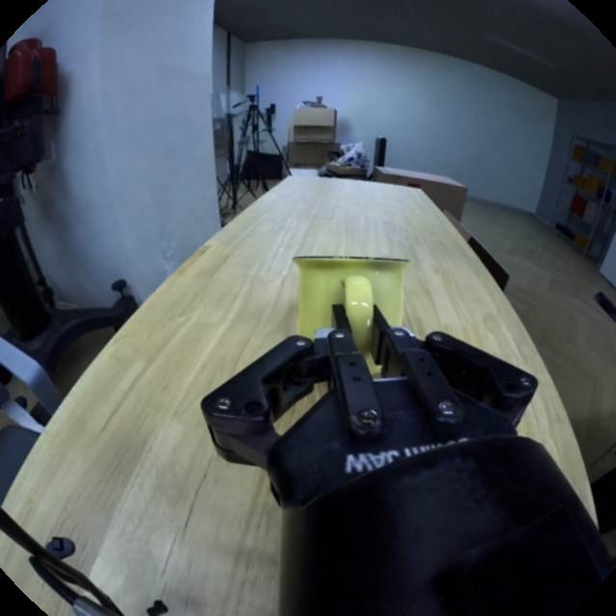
If you measured from the camera, how much farther would the spot at x=434, y=183 be than the spot at x=125, y=52?
1. 170.3cm
2. 46.9cm
3. 24.6cm
4. 89.4cm
Answer: 4. 89.4cm
what is distance between the spot at x=434, y=183 and the spot at x=125, y=52
1. 22.1cm
2. 44.7cm
3. 182.3cm
4. 90.3cm
Answer: 3. 182.3cm
Give me the depth of the spot at x=365, y=301.
1. 15.0cm
2. 27.4cm
3. 4.5cm
4. 8.2cm
Answer: 1. 15.0cm
the spot at x=77, y=520 further from lens than the spot at x=75, y=290
1. No
2. Yes
Answer: 1. No
